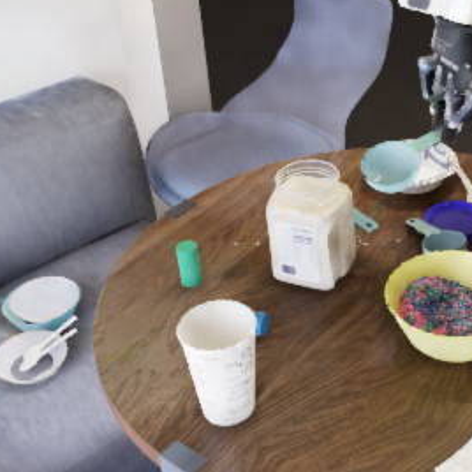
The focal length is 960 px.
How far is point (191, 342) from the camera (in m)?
1.116
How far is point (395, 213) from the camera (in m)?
1.484
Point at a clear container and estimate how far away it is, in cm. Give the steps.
Pixel: (296, 240)
Opposite edges: (306, 160), (314, 288)
Apparent span = √((314 - 306)² + (288 - 160)²) = 128 px
Actual span ≈ 17.7 cm
Distance = focal length · actual span / apparent span = 960 · 17.7 / 128 = 132.8 cm
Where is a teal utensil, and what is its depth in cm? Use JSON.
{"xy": [398, 157], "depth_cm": 133.2}
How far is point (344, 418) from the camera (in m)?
1.112
